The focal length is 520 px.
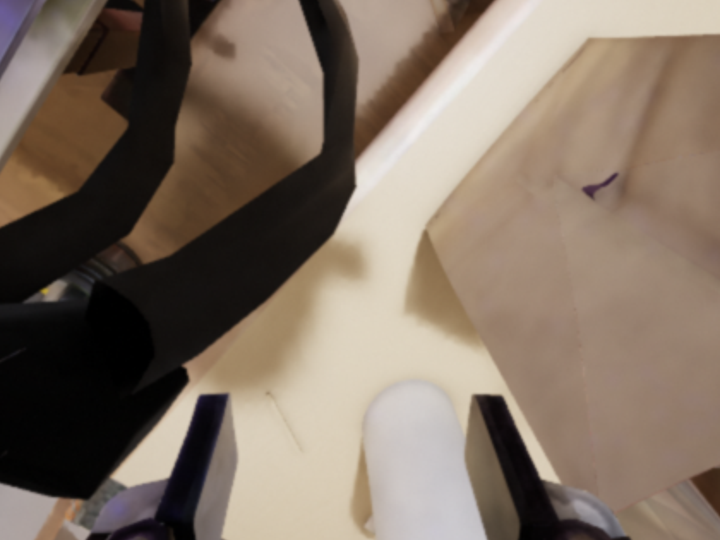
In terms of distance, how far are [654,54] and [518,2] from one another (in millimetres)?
156

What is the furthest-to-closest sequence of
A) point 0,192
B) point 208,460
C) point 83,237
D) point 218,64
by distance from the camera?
point 0,192
point 218,64
point 208,460
point 83,237

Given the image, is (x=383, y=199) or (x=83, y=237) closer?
(x=83, y=237)

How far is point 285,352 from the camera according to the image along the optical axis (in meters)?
0.594

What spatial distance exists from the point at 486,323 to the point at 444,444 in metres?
0.233

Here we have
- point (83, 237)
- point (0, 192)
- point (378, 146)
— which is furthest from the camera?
point (0, 192)

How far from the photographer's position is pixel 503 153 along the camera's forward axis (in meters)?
0.485

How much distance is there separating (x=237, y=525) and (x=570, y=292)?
59.3cm

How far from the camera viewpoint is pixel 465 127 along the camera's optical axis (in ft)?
1.665

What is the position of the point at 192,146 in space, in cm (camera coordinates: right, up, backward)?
(-40.2, 29.5, -123.2)

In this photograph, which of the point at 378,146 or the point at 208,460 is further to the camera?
the point at 378,146

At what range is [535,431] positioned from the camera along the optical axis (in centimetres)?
24.5

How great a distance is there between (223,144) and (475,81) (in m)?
0.871

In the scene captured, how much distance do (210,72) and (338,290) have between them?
828 millimetres

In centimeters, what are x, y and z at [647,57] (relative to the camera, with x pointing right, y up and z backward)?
(19.2, 14.2, -36.3)

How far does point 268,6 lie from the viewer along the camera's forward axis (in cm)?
112.7

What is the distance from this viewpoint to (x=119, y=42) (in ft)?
2.665

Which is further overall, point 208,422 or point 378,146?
point 378,146

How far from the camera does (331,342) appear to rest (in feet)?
1.945

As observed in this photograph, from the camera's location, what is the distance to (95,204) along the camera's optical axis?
0.099 ft

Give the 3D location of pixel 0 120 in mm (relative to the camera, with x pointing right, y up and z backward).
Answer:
(-313, 130, -440)

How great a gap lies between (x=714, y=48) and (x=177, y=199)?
1179 millimetres

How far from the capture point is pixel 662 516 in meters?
0.243
